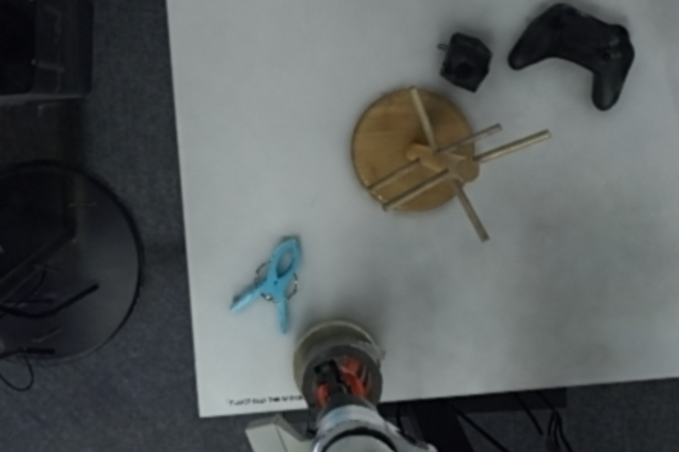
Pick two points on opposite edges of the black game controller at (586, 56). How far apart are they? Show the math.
True size ≈ 14.4 cm
Endpoints: (525, 28), (627, 75)
Apparent size = √((627 − 525)² + (75 − 28)²) = 112 px
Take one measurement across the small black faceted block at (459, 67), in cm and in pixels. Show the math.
True size ≈ 6.5 cm
Endpoints: (454, 85), (470, 36)
Apparent size = √((470 − 454)² + (85 − 36)²) = 52 px
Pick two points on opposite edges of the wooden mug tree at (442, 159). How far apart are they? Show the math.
True size ≈ 14.0 cm
Endpoints: (426, 211), (459, 111)
Apparent size = √((459 − 426)² + (211 − 111)²) = 105 px
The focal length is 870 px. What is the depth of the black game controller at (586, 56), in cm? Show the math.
Depth = focal length × true size ÷ apparent size = 870 × 14.4 ÷ 112 = 111.9 cm
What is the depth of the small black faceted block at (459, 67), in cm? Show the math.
Depth = focal length × true size ÷ apparent size = 870 × 6.5 ÷ 52 = 108.8 cm
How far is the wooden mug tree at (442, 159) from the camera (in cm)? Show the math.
Depth = focal length × true size ÷ apparent size = 870 × 14.0 ÷ 105 = 116.0 cm
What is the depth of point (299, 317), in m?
1.165
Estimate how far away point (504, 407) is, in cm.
182.6
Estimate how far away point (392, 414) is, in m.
1.825
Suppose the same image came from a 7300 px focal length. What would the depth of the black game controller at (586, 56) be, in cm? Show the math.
Depth = focal length × true size ÷ apparent size = 7300 × 14.4 ÷ 112 = 938.6 cm
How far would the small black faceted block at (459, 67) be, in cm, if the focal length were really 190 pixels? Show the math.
Depth = focal length × true size ÷ apparent size = 190 × 6.5 ÷ 52 = 23.8 cm
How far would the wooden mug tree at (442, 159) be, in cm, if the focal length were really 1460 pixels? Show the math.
Depth = focal length × true size ÷ apparent size = 1460 × 14.0 ÷ 105 = 194.7 cm
